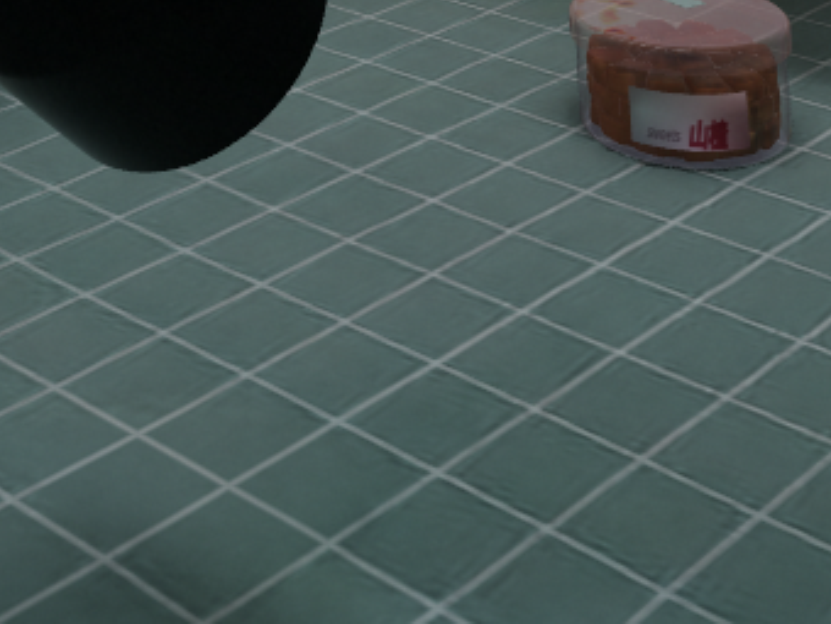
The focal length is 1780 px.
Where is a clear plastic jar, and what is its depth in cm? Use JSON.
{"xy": [646, 99], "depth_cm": 70.2}
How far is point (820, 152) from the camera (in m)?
0.720
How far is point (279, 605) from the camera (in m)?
0.463
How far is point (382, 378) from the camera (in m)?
0.565
